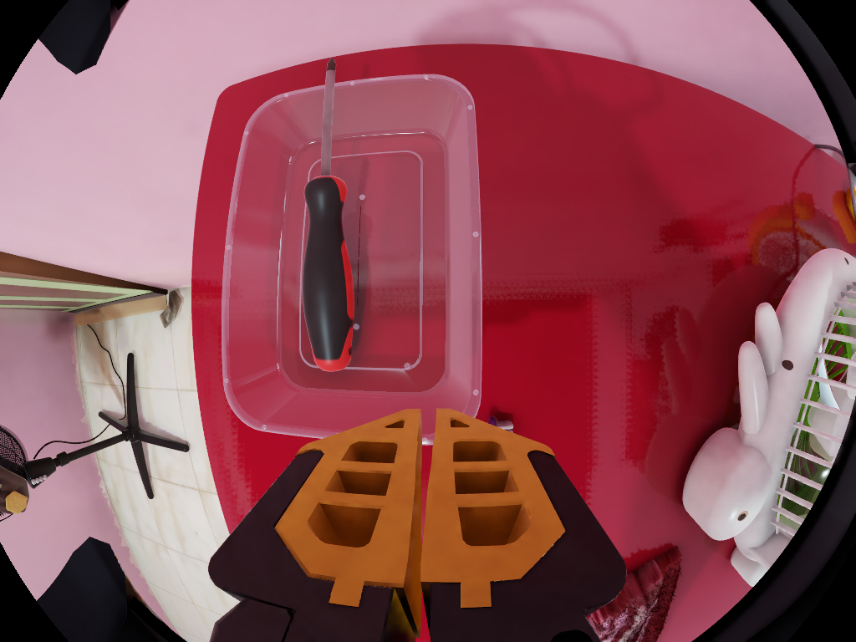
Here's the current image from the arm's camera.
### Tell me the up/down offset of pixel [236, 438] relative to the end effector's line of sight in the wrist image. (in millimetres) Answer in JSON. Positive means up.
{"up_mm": -78}

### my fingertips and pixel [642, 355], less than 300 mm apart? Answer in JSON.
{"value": true}

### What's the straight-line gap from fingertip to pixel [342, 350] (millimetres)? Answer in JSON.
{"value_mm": 71}

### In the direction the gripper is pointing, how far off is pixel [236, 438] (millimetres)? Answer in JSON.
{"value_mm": 44}

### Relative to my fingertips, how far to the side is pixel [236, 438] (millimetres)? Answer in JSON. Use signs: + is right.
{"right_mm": -121}

